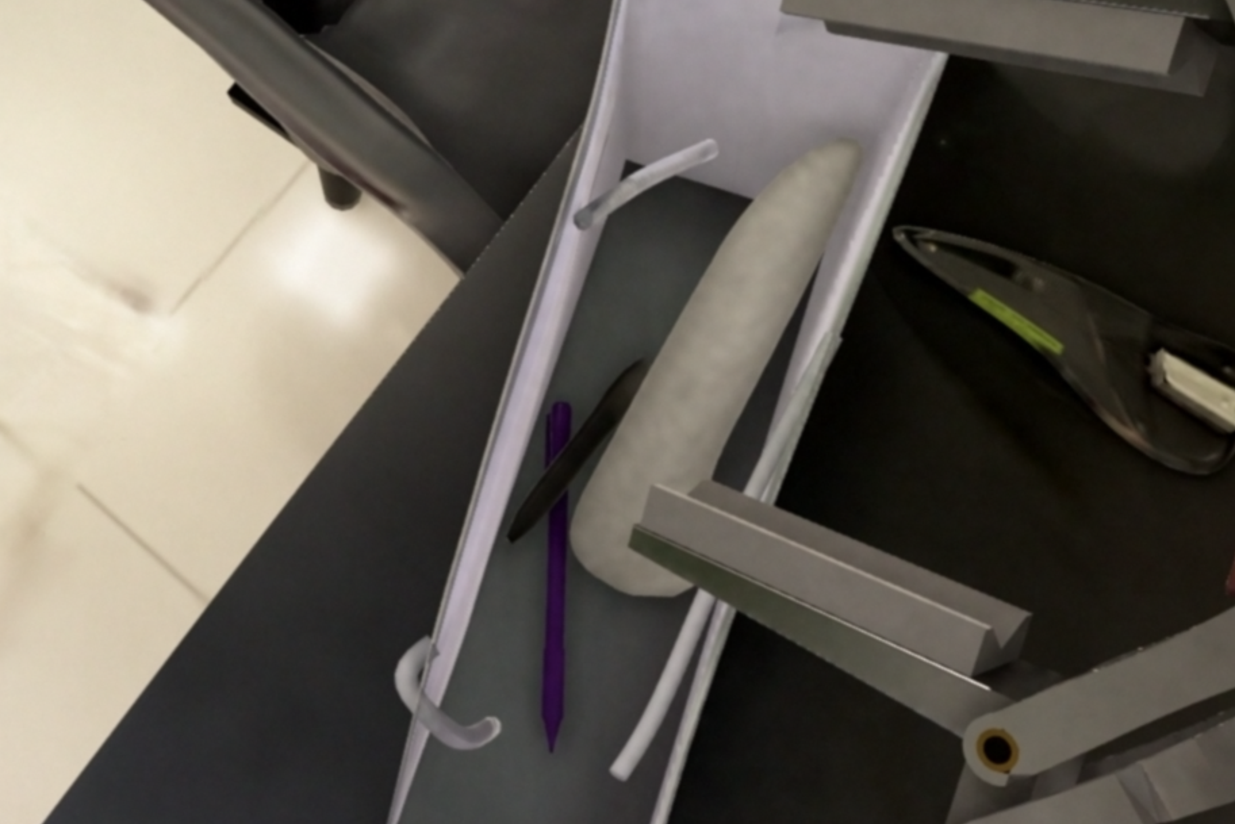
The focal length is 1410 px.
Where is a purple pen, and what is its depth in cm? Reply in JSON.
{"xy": [559, 527], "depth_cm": 57.2}
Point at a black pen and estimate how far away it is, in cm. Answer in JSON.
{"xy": [614, 398], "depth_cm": 58.0}
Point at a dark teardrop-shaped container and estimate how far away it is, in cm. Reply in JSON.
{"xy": [1134, 372], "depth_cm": 57.7}
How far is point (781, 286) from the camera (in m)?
0.51
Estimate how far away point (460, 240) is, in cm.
80.2
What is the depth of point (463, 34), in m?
0.96
